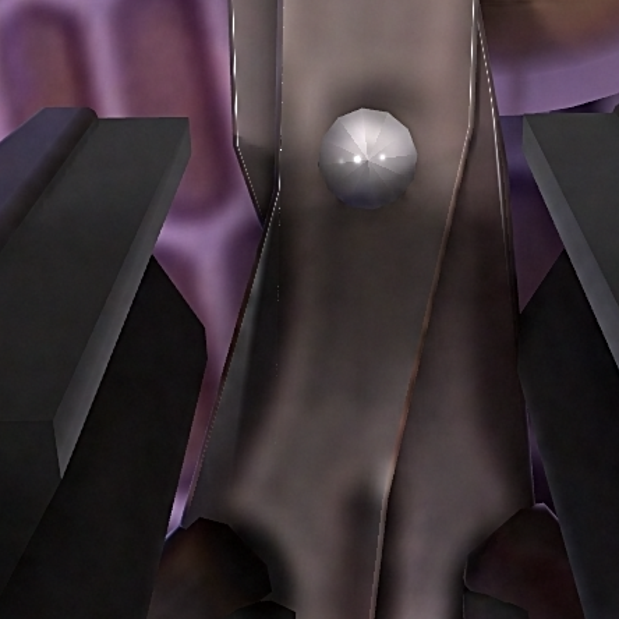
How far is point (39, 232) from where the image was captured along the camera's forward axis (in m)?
0.08

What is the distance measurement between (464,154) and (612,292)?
0.04 m

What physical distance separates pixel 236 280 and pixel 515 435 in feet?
0.18

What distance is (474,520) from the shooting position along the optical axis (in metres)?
0.11

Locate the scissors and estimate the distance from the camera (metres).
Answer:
(424, 615), 0.114 metres

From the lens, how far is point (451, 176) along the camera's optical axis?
10.4 cm

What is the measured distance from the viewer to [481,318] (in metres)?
0.11

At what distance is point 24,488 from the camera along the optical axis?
0.188 ft

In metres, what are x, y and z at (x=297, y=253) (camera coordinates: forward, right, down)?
(0.106, -0.001, -0.005)

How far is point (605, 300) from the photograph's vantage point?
7.0 centimetres

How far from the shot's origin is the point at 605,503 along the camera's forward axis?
7.8 centimetres

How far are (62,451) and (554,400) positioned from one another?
4.7 cm

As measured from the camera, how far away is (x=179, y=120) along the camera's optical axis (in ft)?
0.34

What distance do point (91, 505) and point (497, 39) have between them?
72 mm

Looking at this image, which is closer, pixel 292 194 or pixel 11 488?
pixel 11 488

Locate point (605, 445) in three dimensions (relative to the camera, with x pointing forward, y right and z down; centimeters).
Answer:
(8.2, 1.9, 0.9)
